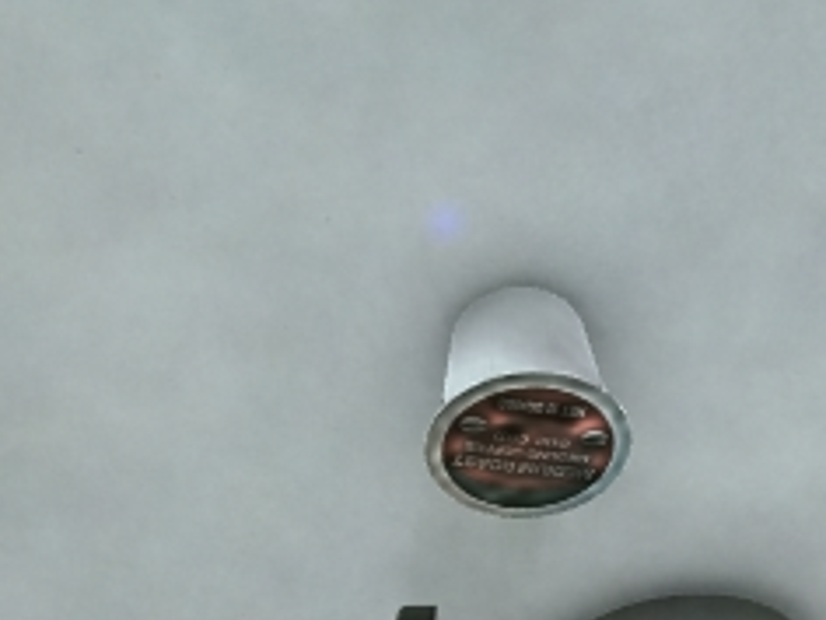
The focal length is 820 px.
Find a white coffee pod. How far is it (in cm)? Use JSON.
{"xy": [551, 411], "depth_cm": 18.8}
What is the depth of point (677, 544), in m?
0.293
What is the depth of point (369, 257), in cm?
21.3
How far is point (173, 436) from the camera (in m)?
0.258
